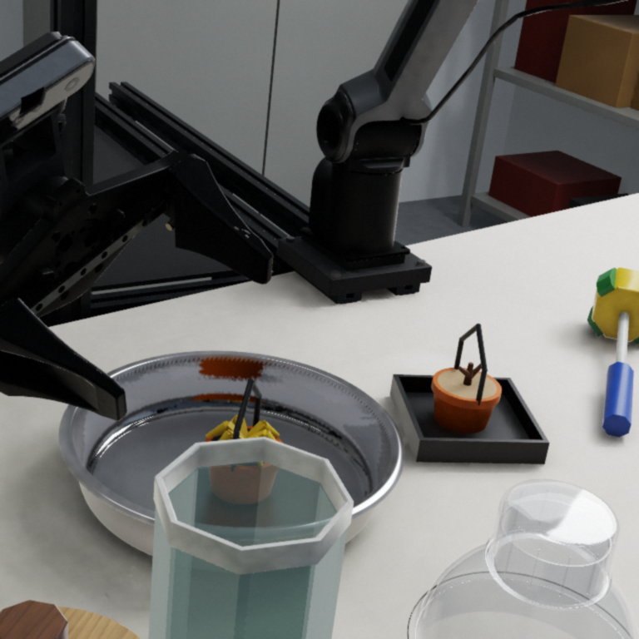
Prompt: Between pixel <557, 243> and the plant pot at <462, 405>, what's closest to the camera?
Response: the plant pot at <462, 405>

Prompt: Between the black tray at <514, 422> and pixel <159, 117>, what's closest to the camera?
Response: the black tray at <514, 422>

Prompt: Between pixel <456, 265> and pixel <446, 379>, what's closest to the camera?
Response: pixel <446, 379>

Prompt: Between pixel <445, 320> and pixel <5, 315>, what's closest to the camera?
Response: pixel <5, 315>

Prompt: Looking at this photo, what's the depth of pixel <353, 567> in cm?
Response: 69.8cm

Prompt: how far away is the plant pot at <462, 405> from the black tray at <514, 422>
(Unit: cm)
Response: 6.8cm

